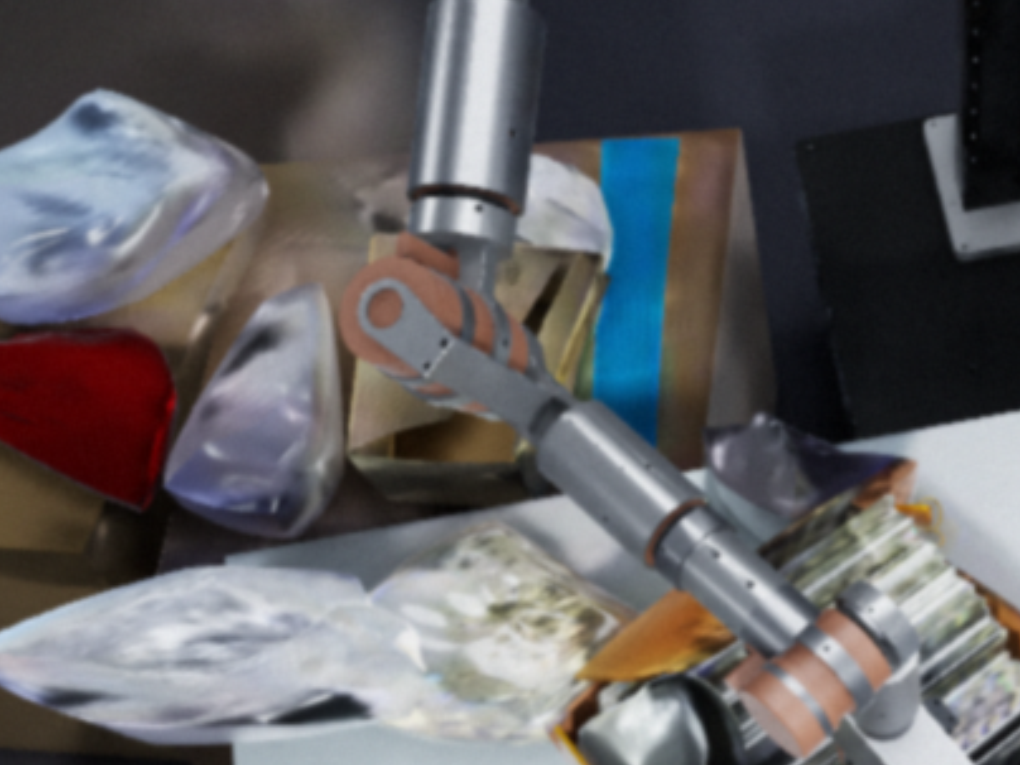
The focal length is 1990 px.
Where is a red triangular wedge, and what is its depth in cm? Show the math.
Location: (84, 402)
Edge pixels: (8, 446), (69, 330)
Span in the image = √((69 - 8)² + (446 - 330)²) = 131 px
Physical span ≈ 13.0 cm
Distance from the camera = focal length · physical span / span in the image = 1990 · 13.0 / 131 = 197.5 cm
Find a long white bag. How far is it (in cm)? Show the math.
Location: (104, 667)
Edge pixels: (189, 568), (200, 744)
Span in the image = √((200 - 189)² + (744 - 568)²) = 176 px
Physical span ≈ 13.4 cm
Distance from the camera = focal length · physical span / span in the image = 1990 · 13.4 / 176 = 151.5 cm
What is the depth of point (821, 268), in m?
2.213
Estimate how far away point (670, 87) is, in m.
2.818
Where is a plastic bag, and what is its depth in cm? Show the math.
Location: (281, 397)
Edge pixels: (224, 527), (330, 316)
Span in the image = √((330 - 224)² + (527 - 316)²) = 236 px
Physical span ≈ 23.6 cm
Distance from the camera = focal length · physical span / span in the image = 1990 · 23.6 / 236 = 199.0 cm
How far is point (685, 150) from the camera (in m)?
2.093
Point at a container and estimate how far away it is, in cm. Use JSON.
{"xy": [637, 751], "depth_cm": 142.8}
